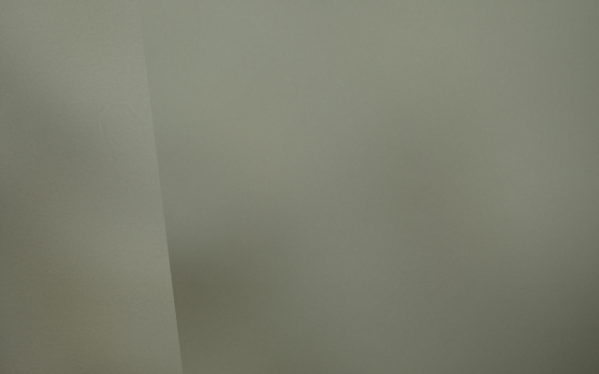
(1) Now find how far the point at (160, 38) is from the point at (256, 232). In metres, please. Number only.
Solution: 0.4
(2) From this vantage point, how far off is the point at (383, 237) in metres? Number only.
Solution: 3.8
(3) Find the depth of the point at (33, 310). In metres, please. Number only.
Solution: 3.9
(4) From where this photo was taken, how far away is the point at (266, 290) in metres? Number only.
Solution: 3.8
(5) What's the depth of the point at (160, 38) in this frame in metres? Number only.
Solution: 3.6
